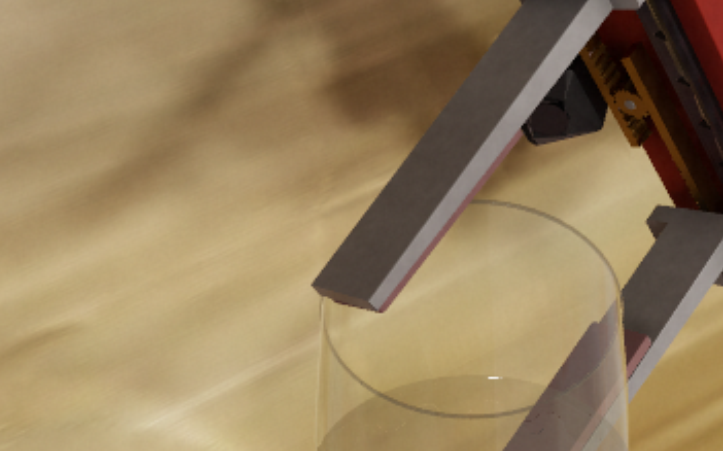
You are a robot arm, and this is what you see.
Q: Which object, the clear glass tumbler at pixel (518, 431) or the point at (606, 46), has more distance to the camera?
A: That's the point at (606, 46).
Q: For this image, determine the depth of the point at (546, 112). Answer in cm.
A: It's 33.6 centimeters away.
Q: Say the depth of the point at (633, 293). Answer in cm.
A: 32.8 centimeters from the camera.
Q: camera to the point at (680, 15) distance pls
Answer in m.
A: The camera is 0.292 meters from the point at (680, 15).
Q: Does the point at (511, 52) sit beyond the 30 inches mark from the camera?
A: no
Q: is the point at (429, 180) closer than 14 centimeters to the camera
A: no
